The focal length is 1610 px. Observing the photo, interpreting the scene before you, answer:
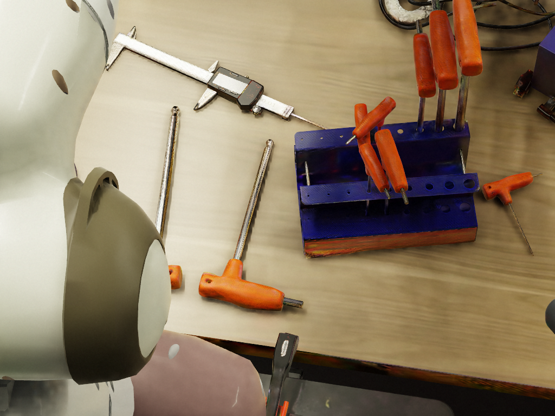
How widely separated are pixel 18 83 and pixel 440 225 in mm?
929

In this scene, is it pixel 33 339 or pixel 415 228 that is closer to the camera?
pixel 33 339

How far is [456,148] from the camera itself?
69.45 inches

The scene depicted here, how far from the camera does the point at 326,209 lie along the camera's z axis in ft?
5.76

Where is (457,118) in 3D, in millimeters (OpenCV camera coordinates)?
(193, -96, 1730)

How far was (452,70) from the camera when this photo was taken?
1.62m

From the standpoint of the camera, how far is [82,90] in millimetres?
922

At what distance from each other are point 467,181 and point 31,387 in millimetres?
868

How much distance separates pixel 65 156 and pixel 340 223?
858mm

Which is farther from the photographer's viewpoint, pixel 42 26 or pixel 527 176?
pixel 527 176

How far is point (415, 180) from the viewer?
5.640ft

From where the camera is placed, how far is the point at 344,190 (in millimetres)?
1713

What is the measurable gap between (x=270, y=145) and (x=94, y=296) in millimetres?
971

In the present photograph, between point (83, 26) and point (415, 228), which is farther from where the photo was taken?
point (415, 228)

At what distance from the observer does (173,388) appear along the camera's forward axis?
1.19 meters

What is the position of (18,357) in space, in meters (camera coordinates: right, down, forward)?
(-0.144, 0.083, 0.893)

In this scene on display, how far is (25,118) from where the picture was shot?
0.88 metres

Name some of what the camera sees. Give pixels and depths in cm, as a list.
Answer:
- small orange hex key [490, 191]: 179.0 cm
- digital caliper [235, 90]: 186.5 cm
- tall hex key [443, 31]: 164.4 cm
